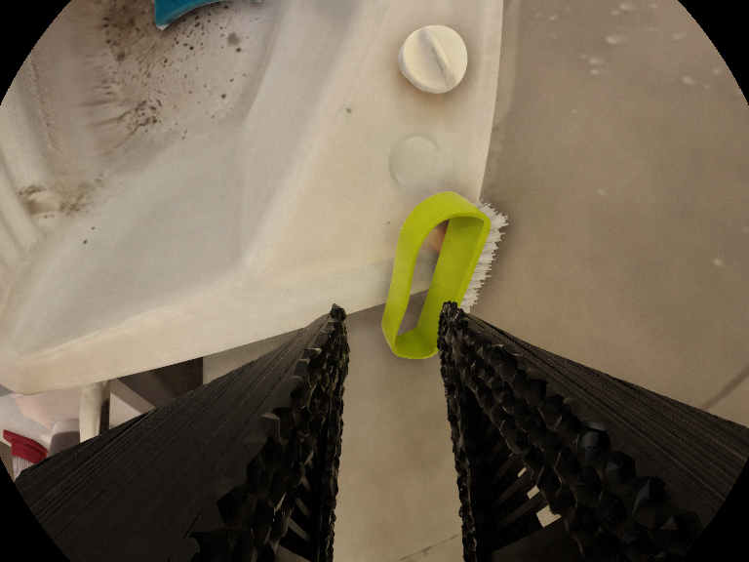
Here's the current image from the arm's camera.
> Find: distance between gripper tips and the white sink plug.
Approx. 9.5 cm
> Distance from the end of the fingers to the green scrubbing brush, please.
Approx. 6.7 cm
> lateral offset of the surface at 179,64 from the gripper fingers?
Left by 21.2 cm
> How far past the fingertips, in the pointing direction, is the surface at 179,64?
Approx. 21.2 cm
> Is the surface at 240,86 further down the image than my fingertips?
No
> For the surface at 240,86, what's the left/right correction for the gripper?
Left by 14.8 cm
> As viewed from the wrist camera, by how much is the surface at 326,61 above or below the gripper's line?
Up by 8.7 cm
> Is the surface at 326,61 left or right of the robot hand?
Left
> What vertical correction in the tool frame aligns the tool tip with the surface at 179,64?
Up by 16.2 cm
